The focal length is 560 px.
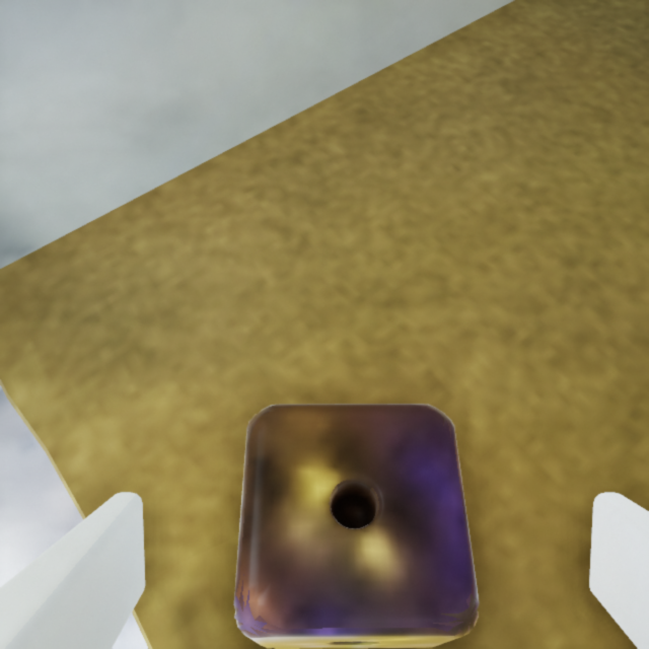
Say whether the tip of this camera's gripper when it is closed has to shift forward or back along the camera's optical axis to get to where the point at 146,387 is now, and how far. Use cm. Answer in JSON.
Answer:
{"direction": "forward", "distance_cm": 4.0}

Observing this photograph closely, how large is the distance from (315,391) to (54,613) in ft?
0.268

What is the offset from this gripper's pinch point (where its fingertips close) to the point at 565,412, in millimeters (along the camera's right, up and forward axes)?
(51, 18, 36)

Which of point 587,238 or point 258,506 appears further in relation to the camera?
point 587,238

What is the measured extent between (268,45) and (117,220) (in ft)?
0.232

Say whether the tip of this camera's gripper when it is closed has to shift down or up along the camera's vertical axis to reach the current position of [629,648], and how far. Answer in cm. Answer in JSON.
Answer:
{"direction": "down", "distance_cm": 2.5}

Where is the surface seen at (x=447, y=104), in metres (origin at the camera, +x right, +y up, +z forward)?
(0.044, 0.079, 0.203)

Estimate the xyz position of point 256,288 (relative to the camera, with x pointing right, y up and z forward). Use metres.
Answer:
(-0.019, 0.010, 0.159)

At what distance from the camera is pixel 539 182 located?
0.182 metres

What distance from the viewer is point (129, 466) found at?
0.429 feet

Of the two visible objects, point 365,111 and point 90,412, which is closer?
point 90,412

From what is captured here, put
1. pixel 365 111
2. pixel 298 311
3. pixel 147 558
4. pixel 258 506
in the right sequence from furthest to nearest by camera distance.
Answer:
pixel 365 111
pixel 298 311
pixel 147 558
pixel 258 506

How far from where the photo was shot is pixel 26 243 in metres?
0.163

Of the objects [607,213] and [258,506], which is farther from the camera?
[607,213]

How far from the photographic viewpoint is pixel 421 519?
3.48 inches

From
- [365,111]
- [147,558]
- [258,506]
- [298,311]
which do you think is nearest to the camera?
[258,506]

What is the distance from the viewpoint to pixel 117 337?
15.0 centimetres

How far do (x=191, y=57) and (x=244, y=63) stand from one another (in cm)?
1.9

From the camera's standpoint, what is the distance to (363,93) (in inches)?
8.13

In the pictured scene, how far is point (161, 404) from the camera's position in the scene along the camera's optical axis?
139 mm

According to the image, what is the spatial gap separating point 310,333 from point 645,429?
0.281 feet

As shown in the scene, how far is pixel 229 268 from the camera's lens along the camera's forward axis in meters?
0.163

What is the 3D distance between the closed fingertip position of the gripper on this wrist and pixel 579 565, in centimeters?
5.1

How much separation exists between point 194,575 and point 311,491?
0.045m

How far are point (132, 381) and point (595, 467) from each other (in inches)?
4.48

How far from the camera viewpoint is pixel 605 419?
0.450 feet

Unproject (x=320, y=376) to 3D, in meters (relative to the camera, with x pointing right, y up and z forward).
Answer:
(-0.001, -0.013, 0.144)
